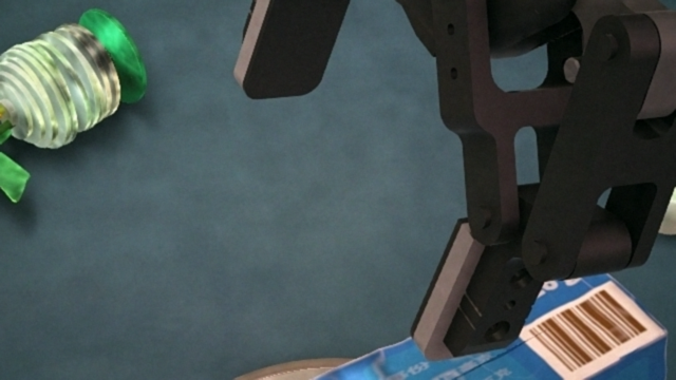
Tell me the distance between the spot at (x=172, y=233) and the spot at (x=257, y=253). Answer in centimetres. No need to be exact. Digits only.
3
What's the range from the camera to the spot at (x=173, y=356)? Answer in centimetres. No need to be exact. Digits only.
68
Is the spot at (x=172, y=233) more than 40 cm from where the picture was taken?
Yes.
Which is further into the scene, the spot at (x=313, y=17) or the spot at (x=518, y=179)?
spot at (x=518, y=179)
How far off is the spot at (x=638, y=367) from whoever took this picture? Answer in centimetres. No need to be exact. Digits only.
62
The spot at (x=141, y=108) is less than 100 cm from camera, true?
Yes.
